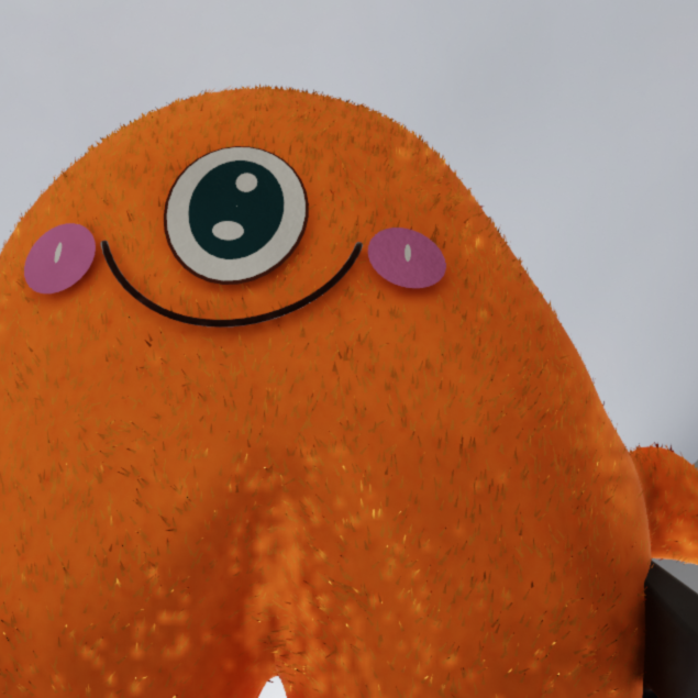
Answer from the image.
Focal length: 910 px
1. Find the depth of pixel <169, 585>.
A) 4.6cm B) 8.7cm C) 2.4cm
B)
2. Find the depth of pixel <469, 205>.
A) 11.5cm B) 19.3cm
A)
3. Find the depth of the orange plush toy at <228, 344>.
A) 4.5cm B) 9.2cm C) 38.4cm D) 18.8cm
B)
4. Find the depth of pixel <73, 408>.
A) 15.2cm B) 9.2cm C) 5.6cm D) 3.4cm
B)
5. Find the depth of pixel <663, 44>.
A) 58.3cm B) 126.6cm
B)
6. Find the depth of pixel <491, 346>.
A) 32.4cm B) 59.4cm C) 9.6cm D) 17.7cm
C)
